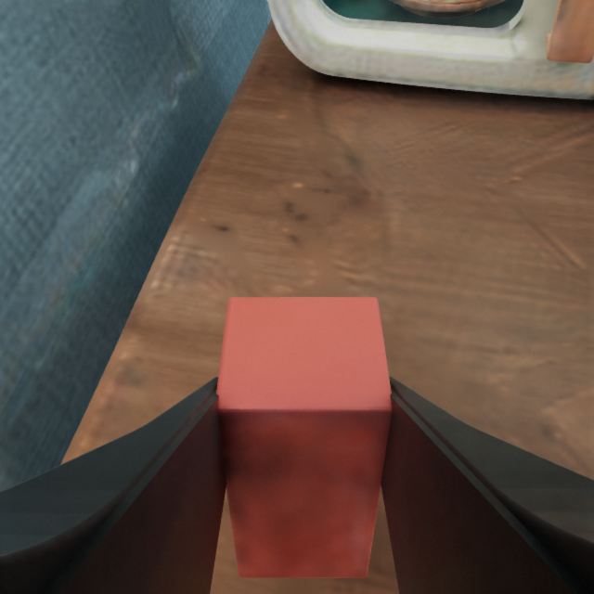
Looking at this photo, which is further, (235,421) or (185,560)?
(235,421)

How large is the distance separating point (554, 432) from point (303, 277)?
4.13 inches

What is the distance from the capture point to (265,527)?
12.5 cm

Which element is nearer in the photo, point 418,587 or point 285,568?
point 418,587

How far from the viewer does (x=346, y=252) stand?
0.252 metres

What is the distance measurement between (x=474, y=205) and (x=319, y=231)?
0.067 meters

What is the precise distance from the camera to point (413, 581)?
90mm

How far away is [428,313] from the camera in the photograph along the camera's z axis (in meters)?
0.232

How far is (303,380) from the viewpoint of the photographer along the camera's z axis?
105 millimetres

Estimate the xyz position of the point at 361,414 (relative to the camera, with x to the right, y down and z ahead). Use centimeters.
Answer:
(1.0, 1.9, 10.1)

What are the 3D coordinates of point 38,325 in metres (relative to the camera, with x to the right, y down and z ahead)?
(-0.115, 0.013, 0.279)

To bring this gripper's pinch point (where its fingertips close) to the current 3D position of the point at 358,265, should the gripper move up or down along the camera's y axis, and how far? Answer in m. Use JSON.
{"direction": "up", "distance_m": 0.031}

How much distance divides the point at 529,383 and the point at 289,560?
0.114 metres

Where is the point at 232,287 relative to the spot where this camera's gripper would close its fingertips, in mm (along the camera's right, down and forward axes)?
(-25, -22, 123)

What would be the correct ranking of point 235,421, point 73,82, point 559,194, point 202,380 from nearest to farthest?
1. point 235,421
2. point 202,380
3. point 559,194
4. point 73,82

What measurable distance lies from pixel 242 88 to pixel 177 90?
0.295 feet

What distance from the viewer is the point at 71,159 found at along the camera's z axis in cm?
30.5

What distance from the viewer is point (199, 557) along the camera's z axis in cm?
9.0

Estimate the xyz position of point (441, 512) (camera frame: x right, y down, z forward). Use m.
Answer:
(0.017, 0.025, 0.073)

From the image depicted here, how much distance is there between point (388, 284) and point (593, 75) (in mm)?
144

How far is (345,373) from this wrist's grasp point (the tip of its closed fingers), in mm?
18

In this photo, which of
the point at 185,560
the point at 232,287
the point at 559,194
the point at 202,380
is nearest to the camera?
the point at 185,560

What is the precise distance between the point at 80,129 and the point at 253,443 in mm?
254

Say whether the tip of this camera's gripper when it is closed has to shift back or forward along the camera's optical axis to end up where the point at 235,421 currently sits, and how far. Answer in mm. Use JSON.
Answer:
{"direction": "back", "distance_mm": 19}

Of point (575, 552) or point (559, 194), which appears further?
point (559, 194)

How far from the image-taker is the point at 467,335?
225mm

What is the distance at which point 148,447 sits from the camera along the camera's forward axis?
0.233 ft
